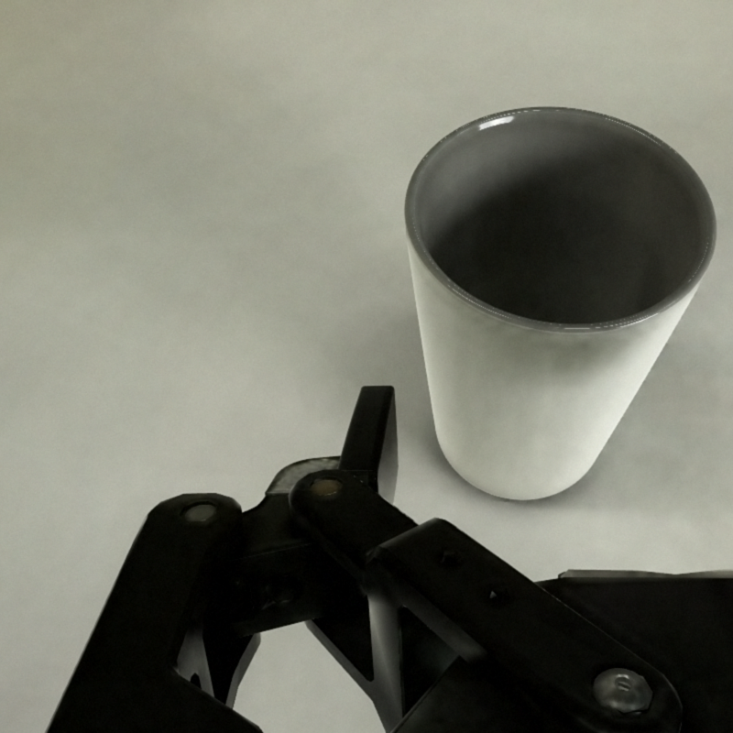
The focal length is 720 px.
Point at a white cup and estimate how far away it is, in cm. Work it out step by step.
Location: (582, 270)
Edges: (436, 433), (620, 120)
Size in pixels = √((620 - 436)² + (433 - 120)²) = 363 px
Physical size ≈ 12.2 cm
Distance = focal length × physical size / size in pixels = 720 × 12.2 / 363 = 24.2 cm
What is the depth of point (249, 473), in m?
0.29
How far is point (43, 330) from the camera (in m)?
0.33
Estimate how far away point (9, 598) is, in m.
0.26
